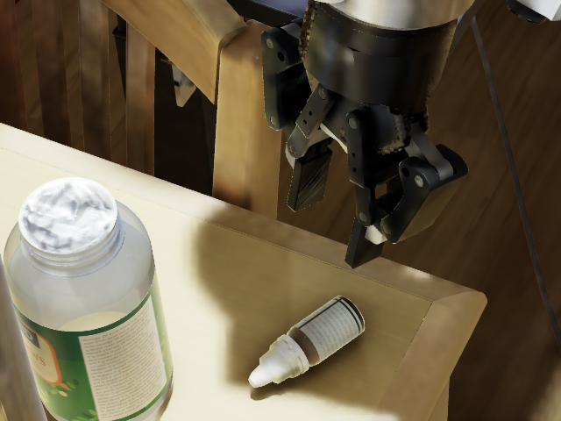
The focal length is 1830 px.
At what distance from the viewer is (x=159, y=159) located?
63.55 inches

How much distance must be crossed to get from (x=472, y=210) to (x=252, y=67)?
3.476ft

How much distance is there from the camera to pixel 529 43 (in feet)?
7.490

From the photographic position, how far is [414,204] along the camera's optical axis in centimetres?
92.2

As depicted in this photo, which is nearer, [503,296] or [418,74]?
[418,74]

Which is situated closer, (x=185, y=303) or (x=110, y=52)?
(x=185, y=303)

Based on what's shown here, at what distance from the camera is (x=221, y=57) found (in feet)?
3.617

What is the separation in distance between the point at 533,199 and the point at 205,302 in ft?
3.562

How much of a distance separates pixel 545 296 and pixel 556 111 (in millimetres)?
282

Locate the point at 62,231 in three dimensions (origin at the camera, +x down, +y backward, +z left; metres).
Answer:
(0.011, -0.940, 0.112)

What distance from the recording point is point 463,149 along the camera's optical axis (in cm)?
218.0

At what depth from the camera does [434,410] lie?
113.7cm

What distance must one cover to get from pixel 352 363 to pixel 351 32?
25.7cm

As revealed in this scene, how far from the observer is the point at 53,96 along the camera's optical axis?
1.309 metres

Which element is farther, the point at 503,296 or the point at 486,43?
the point at 486,43

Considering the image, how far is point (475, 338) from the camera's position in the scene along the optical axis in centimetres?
200.9

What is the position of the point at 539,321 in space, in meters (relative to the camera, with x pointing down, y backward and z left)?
(0.122, -2.019, -0.285)
